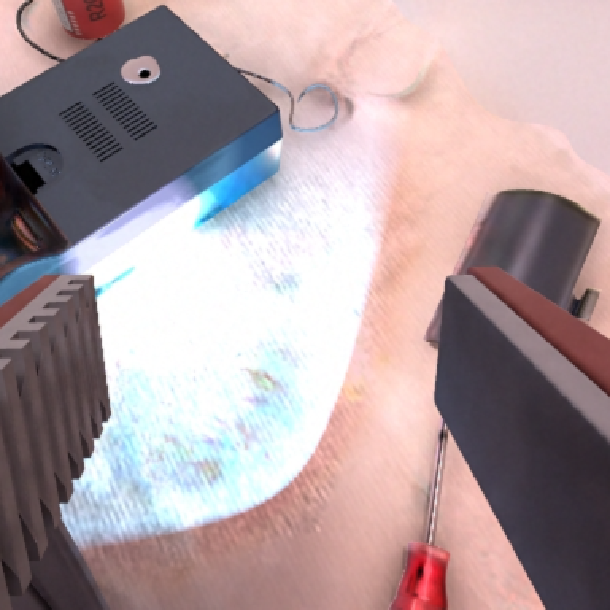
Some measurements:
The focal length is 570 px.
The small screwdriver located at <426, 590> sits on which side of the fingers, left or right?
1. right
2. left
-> 1
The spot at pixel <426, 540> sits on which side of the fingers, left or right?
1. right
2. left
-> 1
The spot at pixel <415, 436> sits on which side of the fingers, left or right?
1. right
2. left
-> 1
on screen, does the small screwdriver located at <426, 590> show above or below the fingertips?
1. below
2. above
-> 1
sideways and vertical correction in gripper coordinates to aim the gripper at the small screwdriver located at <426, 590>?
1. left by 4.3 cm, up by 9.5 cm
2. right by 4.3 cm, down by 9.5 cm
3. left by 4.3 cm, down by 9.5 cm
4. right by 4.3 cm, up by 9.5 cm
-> 2
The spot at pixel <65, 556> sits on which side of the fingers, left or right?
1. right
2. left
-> 2
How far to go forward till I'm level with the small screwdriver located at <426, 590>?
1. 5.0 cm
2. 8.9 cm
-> 1
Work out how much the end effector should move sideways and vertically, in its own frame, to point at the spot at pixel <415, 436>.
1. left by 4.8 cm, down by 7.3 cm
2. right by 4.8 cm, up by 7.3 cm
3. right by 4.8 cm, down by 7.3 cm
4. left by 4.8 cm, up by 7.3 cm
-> 3
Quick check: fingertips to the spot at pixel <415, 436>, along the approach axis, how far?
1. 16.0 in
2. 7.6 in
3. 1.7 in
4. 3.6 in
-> 4
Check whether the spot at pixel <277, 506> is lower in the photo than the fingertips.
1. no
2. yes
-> 2
